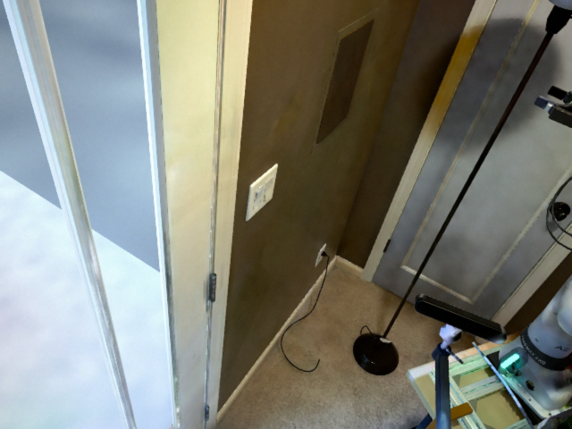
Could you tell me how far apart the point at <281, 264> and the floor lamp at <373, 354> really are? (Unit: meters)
Approximately 0.82 meters.
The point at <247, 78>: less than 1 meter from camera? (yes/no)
yes
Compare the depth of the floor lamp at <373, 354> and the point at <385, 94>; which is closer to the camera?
Should be the point at <385, 94>.
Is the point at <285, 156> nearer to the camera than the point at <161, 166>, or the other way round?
The nearer one is the point at <161, 166>.
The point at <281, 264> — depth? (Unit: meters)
It's 1.57 meters away.
